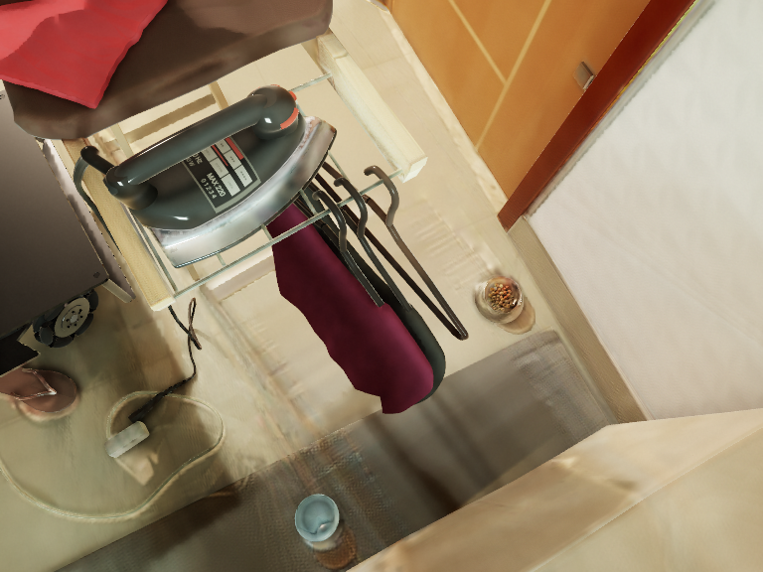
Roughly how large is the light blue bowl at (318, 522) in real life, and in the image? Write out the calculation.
True span: about 10.4 cm
Edges: (295, 517), (338, 517)
Span in pixels = 338 - 295 = 43 px
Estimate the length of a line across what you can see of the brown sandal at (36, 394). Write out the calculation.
True span: about 9.6 cm
Edges: (34, 409), (41, 370)
Span in pixels = sqrt((41 - 34)^2 + (409 - 370)^2) = 40 px
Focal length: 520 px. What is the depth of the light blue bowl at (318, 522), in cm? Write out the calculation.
Distance from the camera = focal length * true span / span in pixels = 520 * 10.4 / 43 = 125.8 cm
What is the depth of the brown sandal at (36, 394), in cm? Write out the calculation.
Distance from the camera = focal length * true span / span in pixels = 520 * 9.6 / 40 = 124.8 cm
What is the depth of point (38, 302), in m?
1.080
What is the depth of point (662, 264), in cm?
105.5
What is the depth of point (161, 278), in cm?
51.4
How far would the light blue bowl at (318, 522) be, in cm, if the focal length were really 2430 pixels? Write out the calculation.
Distance from the camera = focal length * true span / span in pixels = 2430 * 10.4 / 43 = 587.7 cm
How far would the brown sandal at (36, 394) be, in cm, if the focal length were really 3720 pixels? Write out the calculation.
Distance from the camera = focal length * true span / span in pixels = 3720 * 9.6 / 40 = 892.8 cm
